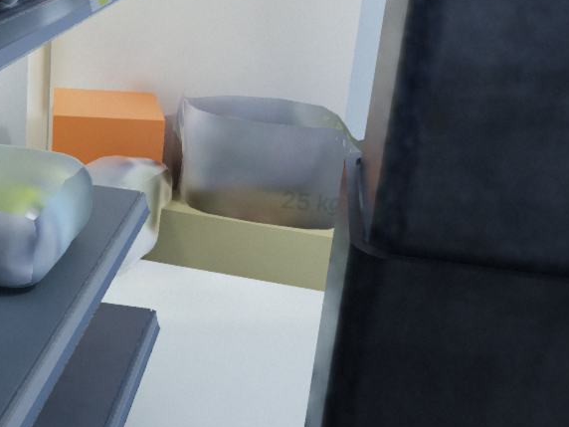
**Question:** Looking at this photo, is the point at (494, 103) farther from the camera than the point at (262, 240)?
A) No
B) Yes
**Answer:** A

**Question:** Tell me the distance from the camera to the point at (225, 249).
A) 2.16 meters
B) 4.25 meters
C) 1.10 meters
**Answer:** A

**Question:** Range to the point at (319, 114)?
A) 1.17 meters
B) 4.77 meters
C) 2.36 meters
D) 0.58 meters
**Answer:** C

